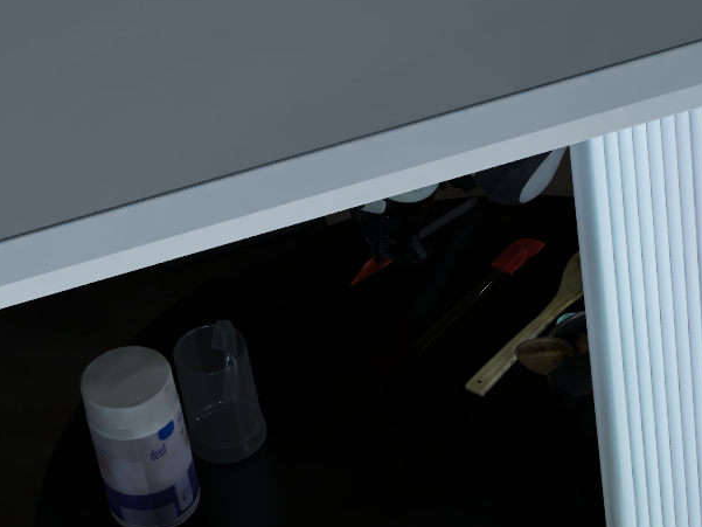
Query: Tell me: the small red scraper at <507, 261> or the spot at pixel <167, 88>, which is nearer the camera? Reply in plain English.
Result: That would be the spot at pixel <167, 88>.
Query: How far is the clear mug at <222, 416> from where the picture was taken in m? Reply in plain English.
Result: Its depth is about 3.55 meters.
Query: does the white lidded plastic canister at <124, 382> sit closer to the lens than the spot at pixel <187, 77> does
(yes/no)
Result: No.
